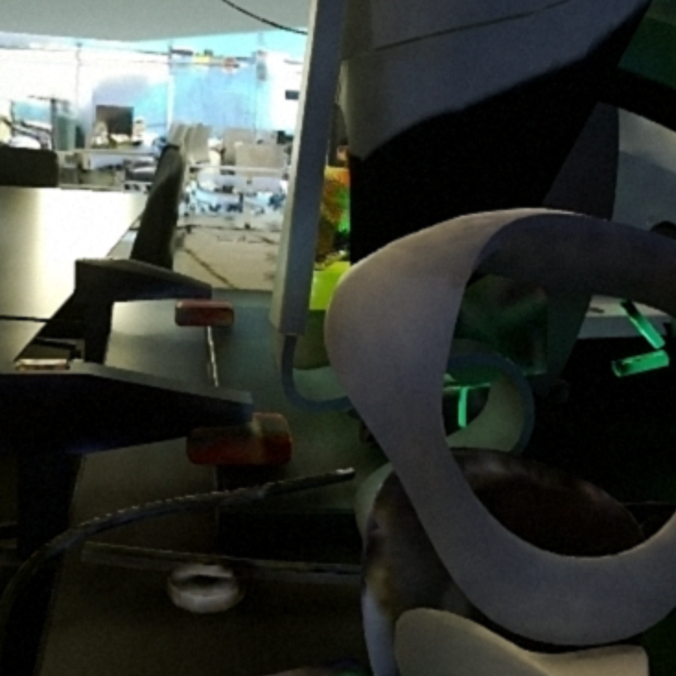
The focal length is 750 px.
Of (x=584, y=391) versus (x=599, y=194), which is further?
(x=584, y=391)

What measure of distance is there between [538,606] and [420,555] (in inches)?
1.00

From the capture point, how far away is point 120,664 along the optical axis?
0.185 meters

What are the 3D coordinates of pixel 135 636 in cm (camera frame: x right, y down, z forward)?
(-5.1, 7.3, 19.5)

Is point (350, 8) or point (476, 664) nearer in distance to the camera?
point (476, 664)

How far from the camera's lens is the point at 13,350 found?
769 millimetres

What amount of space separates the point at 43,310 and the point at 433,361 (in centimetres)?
90.1

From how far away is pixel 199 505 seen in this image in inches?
9.00

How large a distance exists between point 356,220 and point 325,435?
0.122 meters

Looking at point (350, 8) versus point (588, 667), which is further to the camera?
point (350, 8)

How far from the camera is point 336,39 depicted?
18.1cm

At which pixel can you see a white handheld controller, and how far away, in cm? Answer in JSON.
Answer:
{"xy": [524, 623], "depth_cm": 14.1}

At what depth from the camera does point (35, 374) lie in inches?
9.59

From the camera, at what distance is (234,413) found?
267 mm

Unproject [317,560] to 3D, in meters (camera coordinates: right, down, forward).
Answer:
(-0.007, 0.066, 0.236)

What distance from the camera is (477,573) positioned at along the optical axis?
0.459ft

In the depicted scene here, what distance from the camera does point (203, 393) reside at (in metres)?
0.264

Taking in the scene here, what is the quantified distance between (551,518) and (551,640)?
32 millimetres
